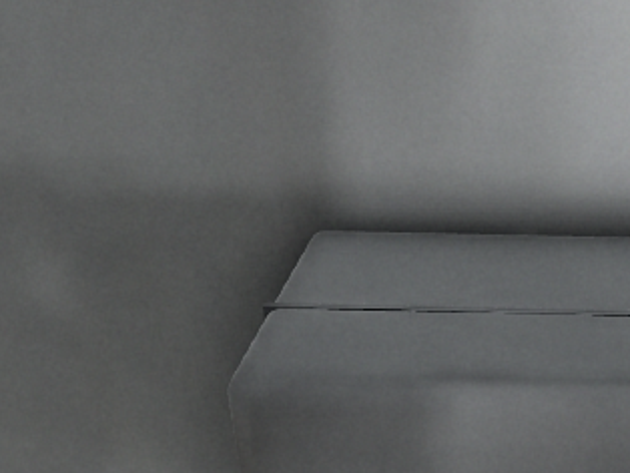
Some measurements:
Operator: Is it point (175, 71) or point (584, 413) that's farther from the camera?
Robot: It's point (175, 71).
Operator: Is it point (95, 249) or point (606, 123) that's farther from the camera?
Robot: It's point (95, 249).
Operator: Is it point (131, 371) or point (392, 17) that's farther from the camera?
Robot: It's point (131, 371).
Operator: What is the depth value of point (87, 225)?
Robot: Approximately 10.4 centimeters.
